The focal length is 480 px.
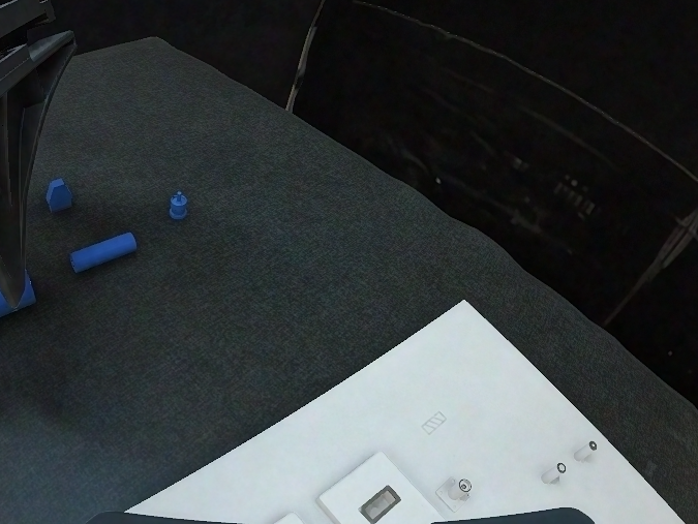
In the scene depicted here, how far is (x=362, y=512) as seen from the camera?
236 millimetres

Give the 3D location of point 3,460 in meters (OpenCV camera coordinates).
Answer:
(-0.190, 0.109, 0.204)

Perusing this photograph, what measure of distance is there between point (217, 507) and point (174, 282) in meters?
0.167

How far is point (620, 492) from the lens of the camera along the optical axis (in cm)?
29.6

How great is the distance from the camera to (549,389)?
351 mm

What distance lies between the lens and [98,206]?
364 millimetres

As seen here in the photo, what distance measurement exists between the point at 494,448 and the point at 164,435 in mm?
211

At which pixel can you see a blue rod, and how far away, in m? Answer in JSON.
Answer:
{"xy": [107, 252], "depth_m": 0.316}

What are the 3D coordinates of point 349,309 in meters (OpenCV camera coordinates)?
(0.000, 0.036, 0.361)

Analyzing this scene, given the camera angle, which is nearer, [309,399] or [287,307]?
[309,399]

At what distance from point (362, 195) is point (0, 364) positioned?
1.145 feet

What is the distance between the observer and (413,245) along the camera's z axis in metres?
0.439

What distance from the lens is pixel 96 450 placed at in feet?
0.754

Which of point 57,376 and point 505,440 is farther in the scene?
point 505,440

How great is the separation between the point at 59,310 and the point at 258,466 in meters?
0.170

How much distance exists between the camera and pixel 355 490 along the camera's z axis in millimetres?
245

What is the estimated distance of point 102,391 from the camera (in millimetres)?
256

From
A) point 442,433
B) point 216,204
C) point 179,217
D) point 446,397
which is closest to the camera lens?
point 442,433
